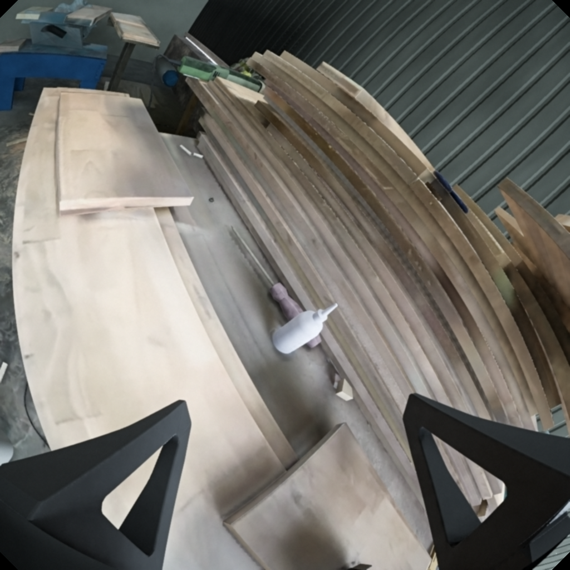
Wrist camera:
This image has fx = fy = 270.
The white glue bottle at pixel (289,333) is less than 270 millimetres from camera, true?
No.
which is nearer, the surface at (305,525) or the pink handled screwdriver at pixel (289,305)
The surface at (305,525).
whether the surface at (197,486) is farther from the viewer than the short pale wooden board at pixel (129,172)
No.
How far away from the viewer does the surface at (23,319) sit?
About 163 millimetres.
